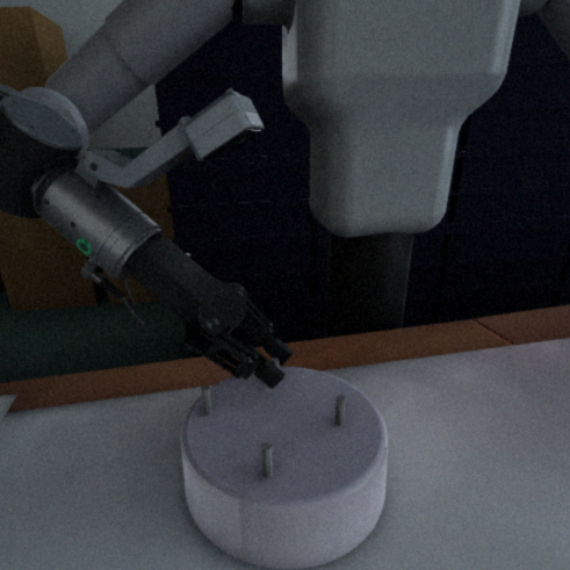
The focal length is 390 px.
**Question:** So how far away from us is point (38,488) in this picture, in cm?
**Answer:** 28.3

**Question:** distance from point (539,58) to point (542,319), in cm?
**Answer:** 148.0

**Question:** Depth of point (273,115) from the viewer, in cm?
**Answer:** 149.2

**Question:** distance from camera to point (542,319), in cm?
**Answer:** 56.5

